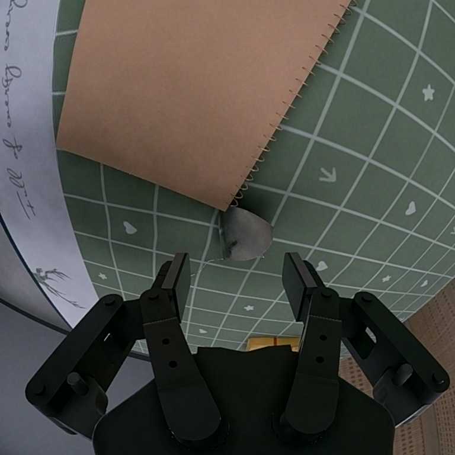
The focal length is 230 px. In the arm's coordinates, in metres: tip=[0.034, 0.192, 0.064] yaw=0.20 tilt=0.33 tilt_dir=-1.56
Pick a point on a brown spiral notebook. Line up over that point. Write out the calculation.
Brown spiral notebook: pixel (218, 76)
Going straight down, the gripper lands at: (239, 223)
Error right in the image ≈ -0.013 m
Error up in the image ≈ 0.097 m
Image right, in the arm's axes = (cos(yaw), sin(yaw)) = (cos(0.20), sin(0.20)) = (0.980, 0.199)
Image up, in the arm's axes = (-sin(yaw), cos(yaw)) = (-0.199, 0.980)
Move = error right · image right + error up · image up = -0.013 · (0.980, 0.199) + 0.097 · (-0.199, 0.980) = (-0.032, 0.092) m
Target = tip + move = (0.034, 0.192) + (-0.032, 0.092) = (0.002, 0.284) m
Length of the move = √((-0.032)² + 0.092²) = 0.097 m
Already lined up (within 0.02 m)? 0.097 ≥ 0.02, so no
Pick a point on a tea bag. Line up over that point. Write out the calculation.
Tea bag: pixel (247, 239)
Going straight down, the gripper lands at: (239, 223)
Error right in the image ≈ 0.007 m
Error up in the image ≈ -0.006 m
Image right, in the arm's axes = (cos(yaw), sin(yaw)) = (cos(0.20), sin(0.20)) = (0.980, 0.199)
Image up, in the arm's axes = (-sin(yaw), cos(yaw)) = (-0.199, 0.980)
Move = error right · image right + error up · image up = 0.007 · (0.980, 0.199) + (-0.006) · (-0.199, 0.980) = (0.008, -0.004) m
Target = tip + move = (0.034, 0.192) + (0.008, -0.004) = (0.042, 0.188) m
Length of the move = √(0.008² + (-0.004)²) = 0.009 m
Already lined up (within 0.02 m)? 0.009 < 0.02, so yes
